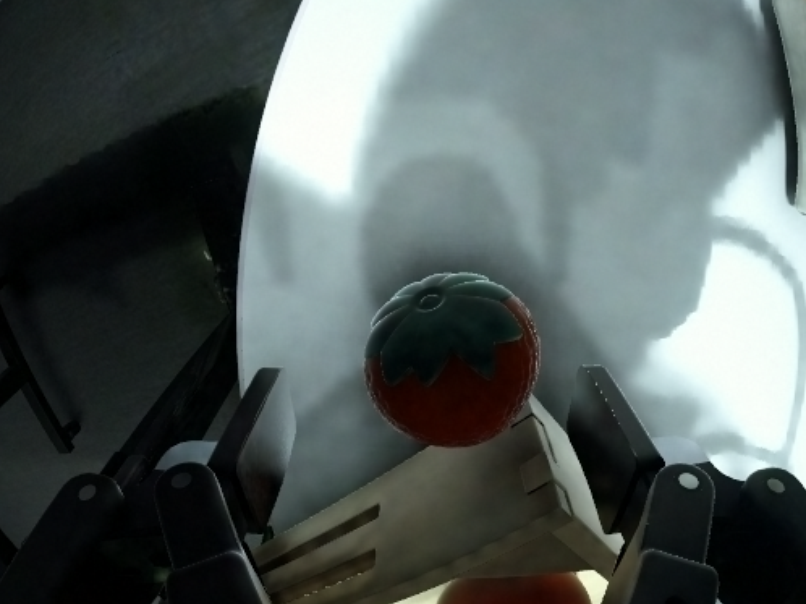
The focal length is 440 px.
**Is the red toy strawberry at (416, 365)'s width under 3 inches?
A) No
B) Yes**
B

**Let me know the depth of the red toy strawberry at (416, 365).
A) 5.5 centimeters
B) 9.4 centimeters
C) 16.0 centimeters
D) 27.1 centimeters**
B

